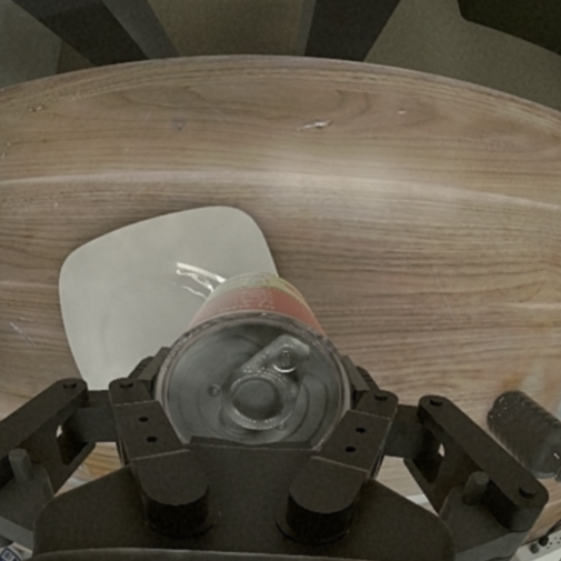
[request] Should the gripper go up or down in the onboard camera view so it's aimed squarely at the plastic bottle seen at (557, 459)?
[reply] Down.
[request] How far in front of the tool tip does the plastic bottle seen at (557, 459) sit along the gripper's pointing direction, ignoring sideways offset?
[reply] Looks like 3 centimetres.
[request] Which side of the fingers is the plastic bottle seen at (557, 459) on, and how far over?
[reply] From here, 27 centimetres to the right.
